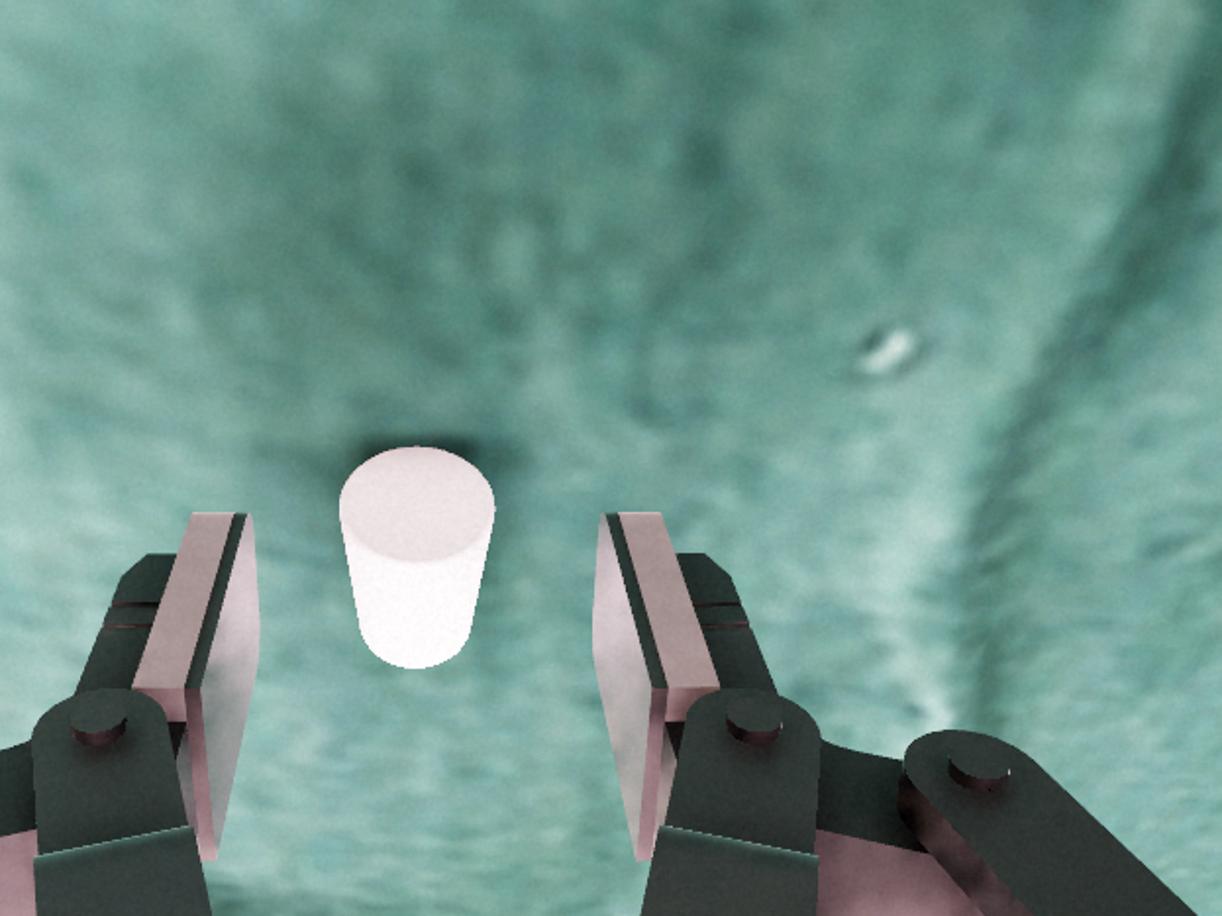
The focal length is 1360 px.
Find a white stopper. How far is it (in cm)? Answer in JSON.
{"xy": [426, 505], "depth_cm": 17.5}
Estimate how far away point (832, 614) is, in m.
0.207
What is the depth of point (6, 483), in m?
0.187
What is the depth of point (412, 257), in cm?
16.2
